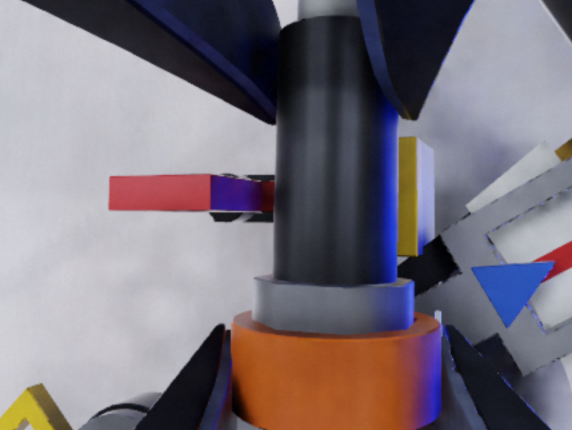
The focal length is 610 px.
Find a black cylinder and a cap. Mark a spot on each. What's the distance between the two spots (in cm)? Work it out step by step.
Black cylinder: pixel (328, 158), depth ≈ 8.9 cm
Cap: pixel (294, 385), depth ≈ 8.1 cm
Gap across the image ≈ 3.1 cm
Depth gap = 8.9 − 8.1 = 0.8 cm
Total distance = √(gap across the image² + depth gap²) = √(3.1² + 0.8²) = 3.2 cm
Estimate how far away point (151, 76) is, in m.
0.19
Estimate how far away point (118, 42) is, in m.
0.08
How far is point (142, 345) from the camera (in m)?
0.18
